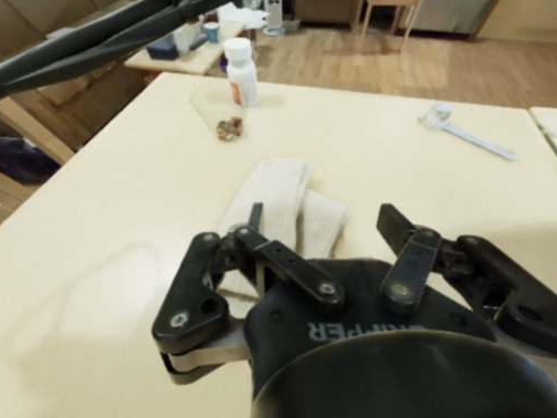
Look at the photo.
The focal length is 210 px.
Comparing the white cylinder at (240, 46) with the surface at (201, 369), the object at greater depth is the white cylinder at (240, 46).
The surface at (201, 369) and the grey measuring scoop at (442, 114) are 44.9 cm apart.
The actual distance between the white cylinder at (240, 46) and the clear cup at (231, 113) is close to 12.2 cm.
